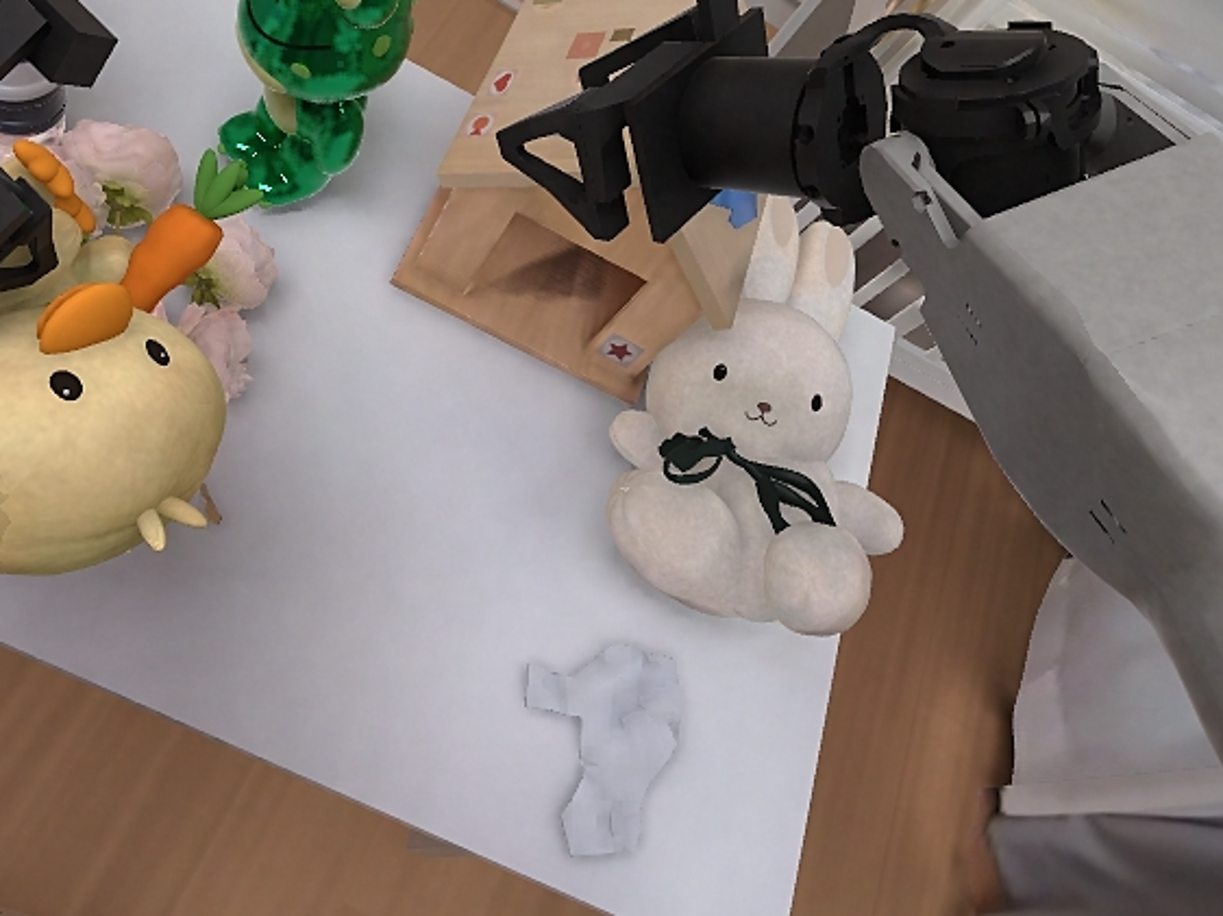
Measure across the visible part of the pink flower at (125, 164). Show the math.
Physical size ≈ 5.8 cm
Edge pixels: (99, 182), (167, 138)
Size in the image = √((167 − 99)² + (182 − 138)²) = 81 px
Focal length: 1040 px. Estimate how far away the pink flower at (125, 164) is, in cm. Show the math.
Distance from the camera = focal length × physical size ÷ size in the image = 1040 × 5.8 ÷ 81 = 74.5 cm
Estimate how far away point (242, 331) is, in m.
0.728
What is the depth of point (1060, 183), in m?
0.366
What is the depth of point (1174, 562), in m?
0.302
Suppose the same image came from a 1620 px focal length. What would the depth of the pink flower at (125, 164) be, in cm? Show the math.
Distance from the camera = focal length × physical size ÷ size in the image = 1620 × 5.8 ÷ 81 = 116.0 cm
